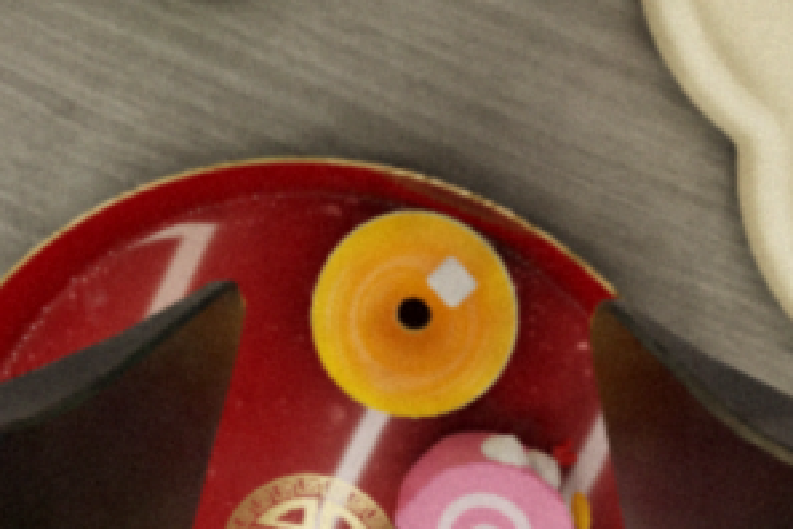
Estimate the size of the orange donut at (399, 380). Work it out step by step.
Actual size: about 6.6 cm
Edge pixels: (415, 211), (415, 416)
Apparent size = 416 - 211 = 205 px
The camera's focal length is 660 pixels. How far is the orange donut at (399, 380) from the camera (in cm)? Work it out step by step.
Depth = focal length * actual size / apparent size = 660 * 6.6 / 205 = 21.2 cm
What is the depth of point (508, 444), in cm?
21.3
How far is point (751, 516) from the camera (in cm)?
7.8
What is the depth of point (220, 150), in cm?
24.9
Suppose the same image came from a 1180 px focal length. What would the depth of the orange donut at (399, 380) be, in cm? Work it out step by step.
Depth = focal length * actual size / apparent size = 1180 * 6.6 / 205 = 38.0 cm
